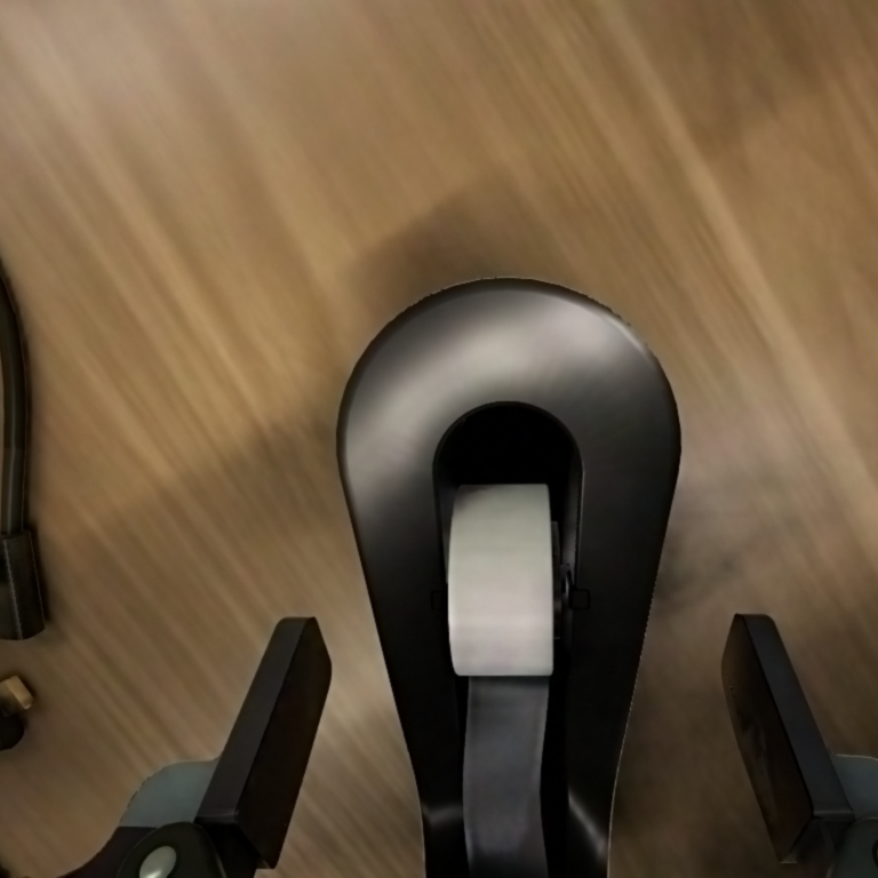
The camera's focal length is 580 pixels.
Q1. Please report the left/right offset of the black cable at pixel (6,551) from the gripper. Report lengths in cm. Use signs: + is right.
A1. -14.8

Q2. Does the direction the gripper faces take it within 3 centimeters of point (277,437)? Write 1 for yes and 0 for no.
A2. 0

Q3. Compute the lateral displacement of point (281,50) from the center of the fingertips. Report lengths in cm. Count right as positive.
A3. -6.4

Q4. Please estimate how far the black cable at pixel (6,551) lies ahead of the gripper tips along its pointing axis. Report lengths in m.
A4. 0.027

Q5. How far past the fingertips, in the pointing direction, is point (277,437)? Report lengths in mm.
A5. 50

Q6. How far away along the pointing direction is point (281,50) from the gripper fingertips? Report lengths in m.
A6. 0.096

